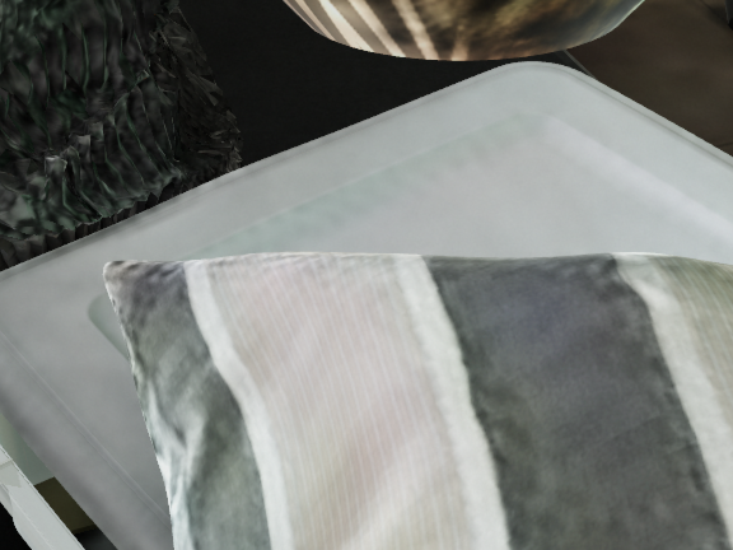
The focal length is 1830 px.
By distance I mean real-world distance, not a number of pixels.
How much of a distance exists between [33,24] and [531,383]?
14.82 inches

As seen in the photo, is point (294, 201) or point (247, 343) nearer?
point (247, 343)

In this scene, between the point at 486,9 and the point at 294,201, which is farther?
the point at 294,201

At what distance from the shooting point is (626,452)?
57.9 cm

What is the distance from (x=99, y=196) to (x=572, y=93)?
11.13 inches

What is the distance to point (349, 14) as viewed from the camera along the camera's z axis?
0.68 metres

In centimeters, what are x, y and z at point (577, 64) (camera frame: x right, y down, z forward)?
(15.8, -15.8, 136.9)

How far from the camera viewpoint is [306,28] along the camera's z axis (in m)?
1.40

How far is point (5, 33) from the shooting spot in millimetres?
863

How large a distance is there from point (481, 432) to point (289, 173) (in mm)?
386

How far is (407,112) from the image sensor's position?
1.02m

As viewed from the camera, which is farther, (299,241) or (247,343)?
(299,241)

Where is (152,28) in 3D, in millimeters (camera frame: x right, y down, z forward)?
(-109, -126, 933)

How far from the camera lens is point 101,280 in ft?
2.92

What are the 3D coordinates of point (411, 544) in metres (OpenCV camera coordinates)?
(0.015, 0.087, 0.590)

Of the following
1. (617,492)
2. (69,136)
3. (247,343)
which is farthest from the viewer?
(69,136)

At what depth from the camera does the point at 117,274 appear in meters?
0.77

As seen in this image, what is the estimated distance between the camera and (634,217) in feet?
3.14

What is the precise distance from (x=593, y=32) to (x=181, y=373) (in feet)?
0.68

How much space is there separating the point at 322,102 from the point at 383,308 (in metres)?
0.68

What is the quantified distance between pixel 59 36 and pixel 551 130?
0.927 feet

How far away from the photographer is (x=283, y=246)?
0.93m

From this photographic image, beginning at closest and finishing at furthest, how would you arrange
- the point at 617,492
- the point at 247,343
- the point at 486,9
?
the point at 617,492, the point at 486,9, the point at 247,343
